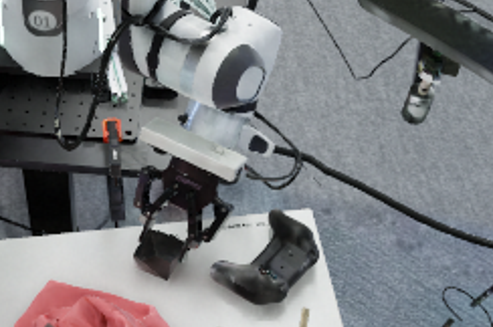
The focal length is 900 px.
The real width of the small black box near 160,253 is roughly 0.06 m.
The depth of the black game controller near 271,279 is 1.22 m.
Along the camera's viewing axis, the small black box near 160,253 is 1.23 m out.
